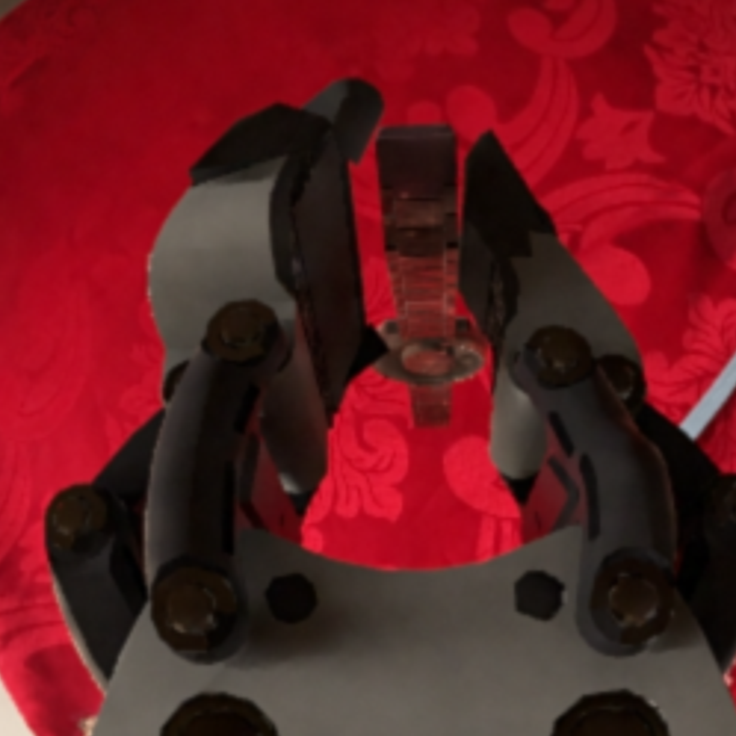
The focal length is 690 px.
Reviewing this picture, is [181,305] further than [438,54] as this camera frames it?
No

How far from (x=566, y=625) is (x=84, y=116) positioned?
0.422m

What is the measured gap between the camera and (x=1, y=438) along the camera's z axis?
0.344 metres

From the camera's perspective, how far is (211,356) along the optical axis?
3.14 inches

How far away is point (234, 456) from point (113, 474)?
1.09 inches

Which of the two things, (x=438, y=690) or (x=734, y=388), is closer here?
(x=438, y=690)

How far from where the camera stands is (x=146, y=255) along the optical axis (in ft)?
1.202

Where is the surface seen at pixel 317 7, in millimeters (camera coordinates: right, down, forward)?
(-33, -228, 398)

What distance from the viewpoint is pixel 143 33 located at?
403 mm

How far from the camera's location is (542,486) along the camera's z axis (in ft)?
0.285

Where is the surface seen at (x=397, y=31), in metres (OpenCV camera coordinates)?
(0.018, -0.206, 0.389)

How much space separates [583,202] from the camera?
35.3 cm

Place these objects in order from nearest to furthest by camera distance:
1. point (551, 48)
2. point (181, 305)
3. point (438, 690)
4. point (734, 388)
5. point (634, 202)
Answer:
point (438, 690)
point (181, 305)
point (734, 388)
point (634, 202)
point (551, 48)

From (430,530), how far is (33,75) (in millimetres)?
383

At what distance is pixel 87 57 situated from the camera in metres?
0.402

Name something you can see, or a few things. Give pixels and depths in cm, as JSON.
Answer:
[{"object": "light grey tweezers", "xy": [707, 400], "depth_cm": 31.8}, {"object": "silver wristwatch", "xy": [418, 258], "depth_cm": 14.2}]

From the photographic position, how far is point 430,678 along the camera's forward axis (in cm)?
6.5

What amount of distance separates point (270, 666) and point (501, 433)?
5.0 cm
